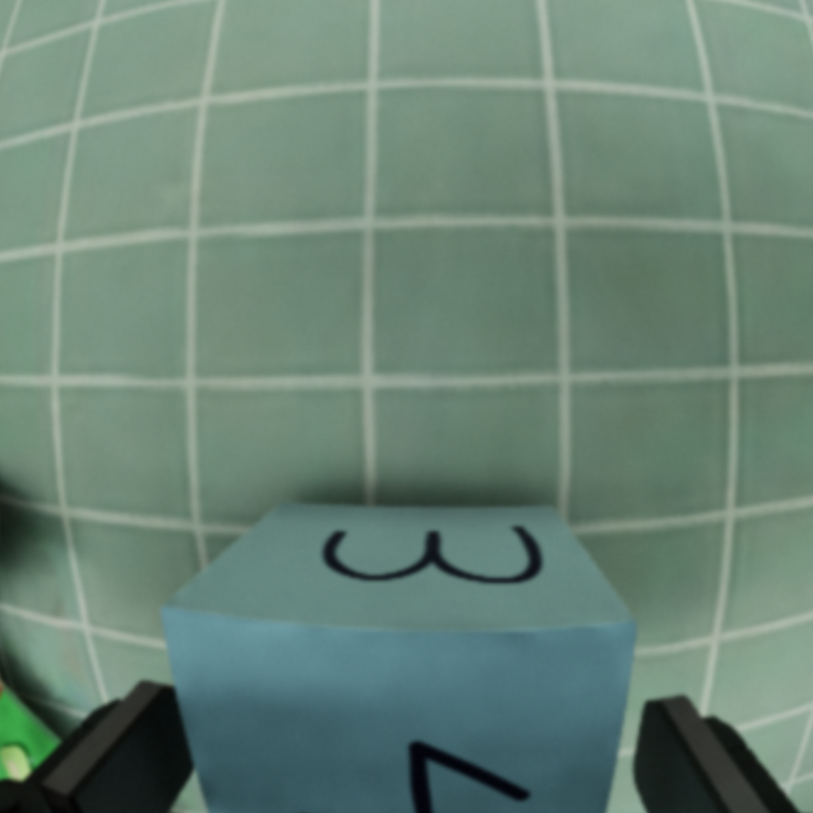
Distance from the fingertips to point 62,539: 11.9 cm.
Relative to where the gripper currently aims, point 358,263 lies 1.5 cm left and 9.4 cm up.
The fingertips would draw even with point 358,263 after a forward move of 4.4 cm.
